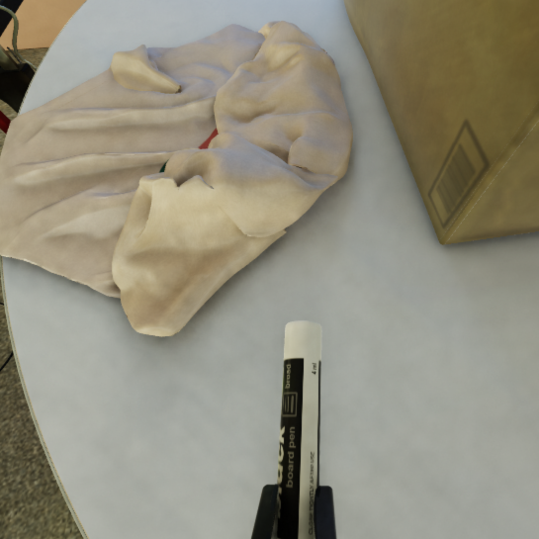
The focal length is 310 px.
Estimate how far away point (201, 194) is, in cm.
21.6
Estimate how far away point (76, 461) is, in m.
0.19
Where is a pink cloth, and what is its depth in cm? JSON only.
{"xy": [149, 200], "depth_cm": 23.5}
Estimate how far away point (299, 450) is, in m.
0.13
